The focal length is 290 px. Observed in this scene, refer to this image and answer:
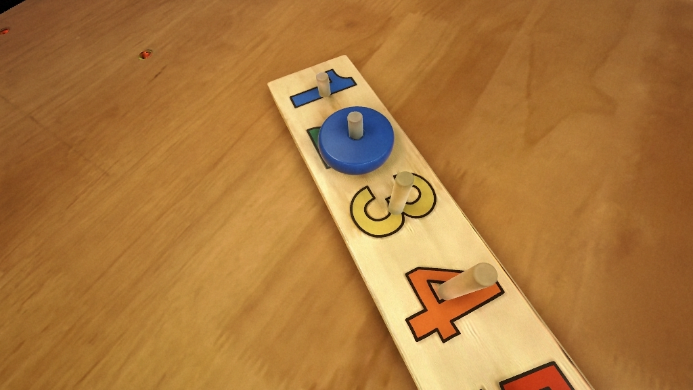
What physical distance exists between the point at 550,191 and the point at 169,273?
0.193 metres

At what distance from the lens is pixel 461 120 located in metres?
0.171

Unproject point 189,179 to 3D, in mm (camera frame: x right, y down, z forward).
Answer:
(-87, -9, 161)

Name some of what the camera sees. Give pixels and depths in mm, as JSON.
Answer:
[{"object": "blue ring", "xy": [343, 152], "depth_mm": 137}]

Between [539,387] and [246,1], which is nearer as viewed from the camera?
[539,387]

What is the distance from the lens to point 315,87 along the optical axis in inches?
6.76

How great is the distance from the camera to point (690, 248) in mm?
132

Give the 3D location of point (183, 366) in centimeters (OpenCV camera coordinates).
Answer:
(-6.7, 7.1, 12.0)

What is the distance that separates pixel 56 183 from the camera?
6.43 inches

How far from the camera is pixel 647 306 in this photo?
12.2 cm

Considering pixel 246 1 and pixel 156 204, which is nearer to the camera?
pixel 156 204

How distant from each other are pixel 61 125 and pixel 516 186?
0.895ft

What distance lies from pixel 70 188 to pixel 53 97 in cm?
8.3

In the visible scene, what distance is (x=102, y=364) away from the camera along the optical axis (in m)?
0.121

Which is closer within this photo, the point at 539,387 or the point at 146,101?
the point at 539,387

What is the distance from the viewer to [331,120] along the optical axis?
0.146m

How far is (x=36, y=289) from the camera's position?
0.448 ft

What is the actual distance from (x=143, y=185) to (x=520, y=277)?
0.648 feet
